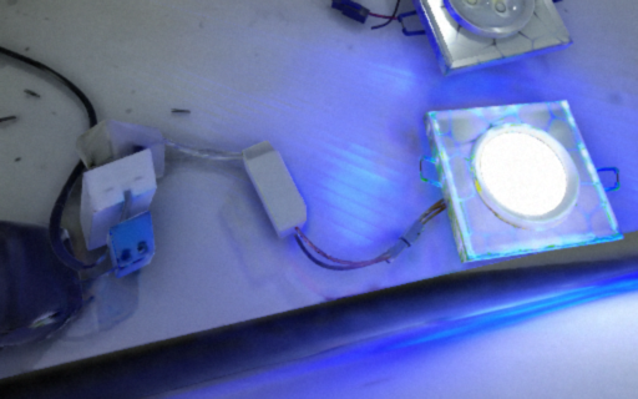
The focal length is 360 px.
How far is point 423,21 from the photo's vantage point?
209mm

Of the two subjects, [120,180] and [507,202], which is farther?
[507,202]

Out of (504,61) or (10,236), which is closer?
(10,236)

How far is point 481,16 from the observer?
207 mm

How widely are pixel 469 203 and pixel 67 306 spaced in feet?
0.615

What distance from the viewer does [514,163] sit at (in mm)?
187

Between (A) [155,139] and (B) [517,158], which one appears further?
(B) [517,158]

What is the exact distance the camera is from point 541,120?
7.83 inches

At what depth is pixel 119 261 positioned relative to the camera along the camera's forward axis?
0.467 ft

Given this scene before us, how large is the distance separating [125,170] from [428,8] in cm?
18.2

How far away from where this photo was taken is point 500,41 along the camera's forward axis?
8.15 inches

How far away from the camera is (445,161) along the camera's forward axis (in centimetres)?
18.5

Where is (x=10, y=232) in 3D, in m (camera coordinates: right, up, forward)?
(-0.116, -0.012, 0.136)

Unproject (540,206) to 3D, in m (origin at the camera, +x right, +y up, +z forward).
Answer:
(0.111, -0.003, 0.180)

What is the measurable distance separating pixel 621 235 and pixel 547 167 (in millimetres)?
47

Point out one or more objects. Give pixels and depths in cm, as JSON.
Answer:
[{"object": "blue connector", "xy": [140, 241], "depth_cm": 14.6}, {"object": "black power cord", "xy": [60, 252], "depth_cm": 13.9}, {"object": "off-white angled plug", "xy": [130, 173], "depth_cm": 14.3}, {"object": "lit square spotlight", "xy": [502, 195], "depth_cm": 18.0}]

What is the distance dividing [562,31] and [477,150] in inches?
4.01

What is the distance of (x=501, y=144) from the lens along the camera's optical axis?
0.622 ft
